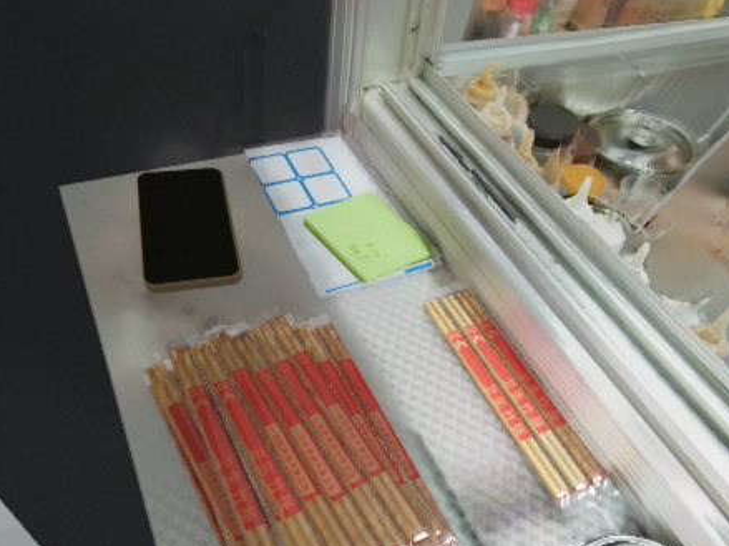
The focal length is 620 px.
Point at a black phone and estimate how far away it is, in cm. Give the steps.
Position in the image: (173, 221)
Edge pixels: (141, 233), (234, 226)
Apparent span = sqrt((234 - 141)^2 + (233 - 226)^2) = 93 px
Physical span: about 7.7 cm
Distance from the camera = focal length * physical span / apparent span = 620 * 7.7 / 93 = 51.3 cm
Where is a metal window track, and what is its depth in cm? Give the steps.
Position in the image: (557, 302)
Edge pixels: (593, 456), (714, 352)
Apparent span = sqrt((714 - 593)^2 + (456 - 352)^2) = 160 px
Physical span: about 10.7 cm
Distance from the camera = focal length * physical span / apparent span = 620 * 10.7 / 160 = 41.5 cm
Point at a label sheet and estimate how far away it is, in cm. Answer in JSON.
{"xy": [309, 173], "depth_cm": 60.8}
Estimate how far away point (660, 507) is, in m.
0.394
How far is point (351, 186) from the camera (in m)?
0.602
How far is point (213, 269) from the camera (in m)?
0.506
